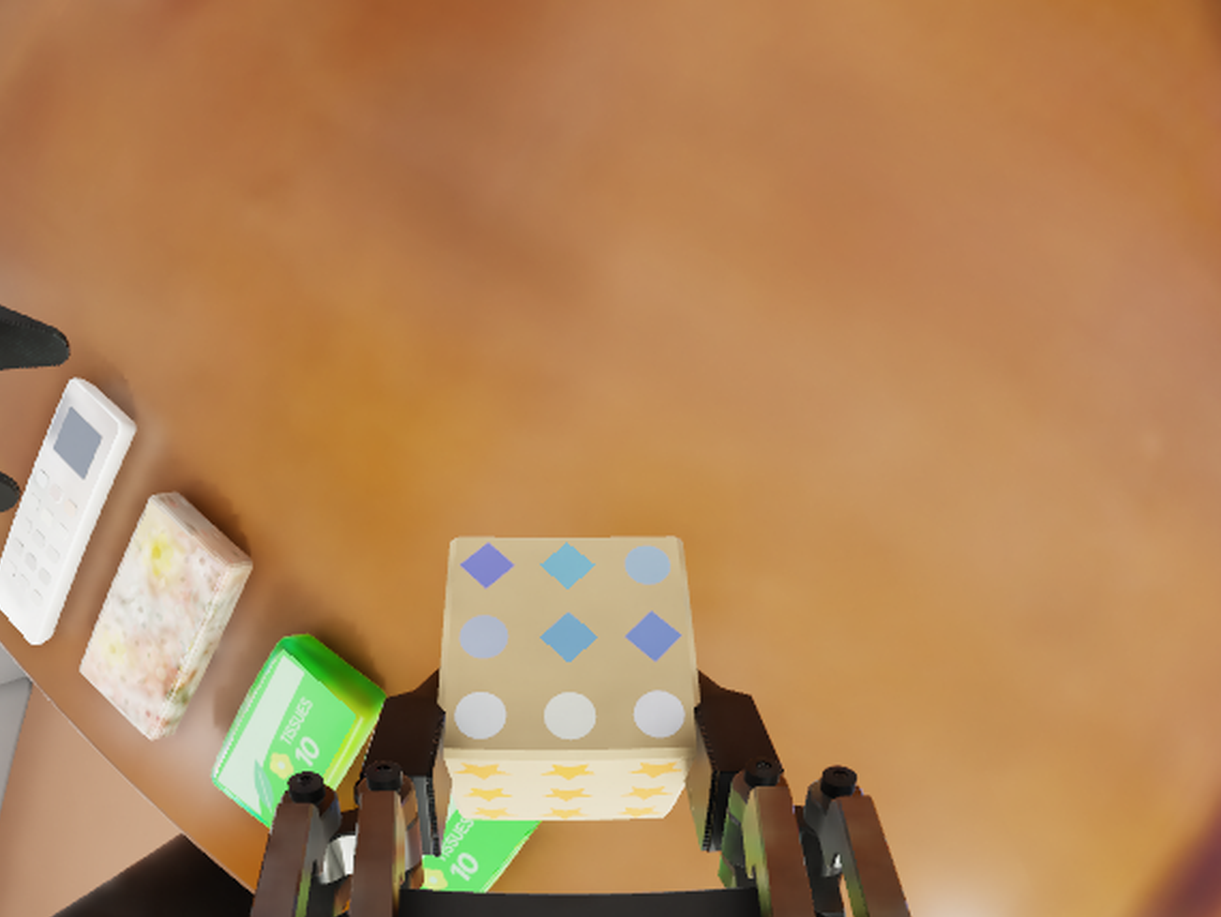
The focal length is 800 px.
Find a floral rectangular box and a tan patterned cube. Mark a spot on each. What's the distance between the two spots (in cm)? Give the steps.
Floral rectangular box: at (129, 660), depth ≈ 31.3 cm
Tan patterned cube: at (551, 620), depth ≈ 16.6 cm
Offset in the image plane ≈ 19.5 cm
Depth offset = 31.3 - 16.6 = 14.7 cm
Straight-line distance = √(offset in the image plane² + depth offset²) = √(19.5² + 14.7²) = 24.4 cm
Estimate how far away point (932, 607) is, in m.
0.26
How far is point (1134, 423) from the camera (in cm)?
24.1
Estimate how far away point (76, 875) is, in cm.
130.8
